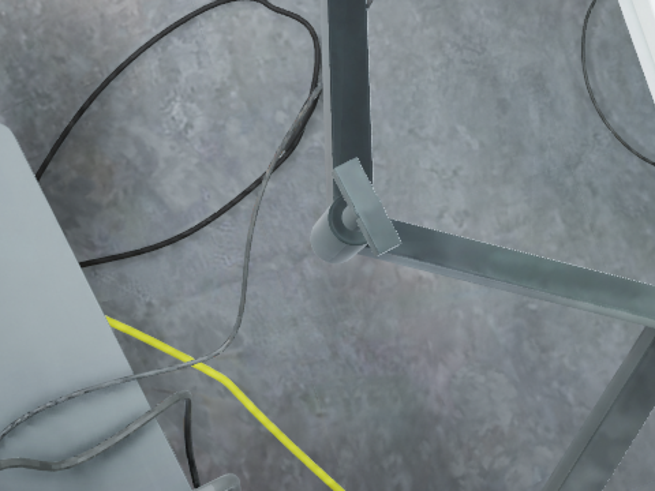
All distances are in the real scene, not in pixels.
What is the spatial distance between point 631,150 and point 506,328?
0.32 meters

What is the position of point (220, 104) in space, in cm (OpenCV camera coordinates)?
(-14.6, -19.2, 154.5)

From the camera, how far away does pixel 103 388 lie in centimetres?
70.9

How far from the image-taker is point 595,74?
164.5 centimetres

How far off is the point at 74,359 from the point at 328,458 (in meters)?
0.82

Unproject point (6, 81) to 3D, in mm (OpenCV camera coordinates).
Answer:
(-427, -218, 1502)

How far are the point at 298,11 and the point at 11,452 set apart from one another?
39.69 inches

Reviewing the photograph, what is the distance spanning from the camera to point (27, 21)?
1.52 metres

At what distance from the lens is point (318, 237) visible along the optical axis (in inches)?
20.53

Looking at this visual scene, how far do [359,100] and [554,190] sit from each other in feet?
3.75

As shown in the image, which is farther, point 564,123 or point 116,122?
point 564,123

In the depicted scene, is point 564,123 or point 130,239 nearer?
point 130,239

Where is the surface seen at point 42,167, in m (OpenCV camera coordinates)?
(-0.372, -0.103, 1.481)

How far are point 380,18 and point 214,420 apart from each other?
0.60 meters

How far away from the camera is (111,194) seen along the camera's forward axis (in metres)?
1.50

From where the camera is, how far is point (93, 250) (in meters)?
1.48

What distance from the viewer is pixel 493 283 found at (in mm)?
531

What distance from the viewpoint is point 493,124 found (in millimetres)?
1606

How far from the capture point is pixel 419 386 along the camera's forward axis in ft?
5.01

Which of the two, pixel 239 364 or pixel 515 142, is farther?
pixel 515 142

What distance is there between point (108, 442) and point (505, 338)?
36.95 inches
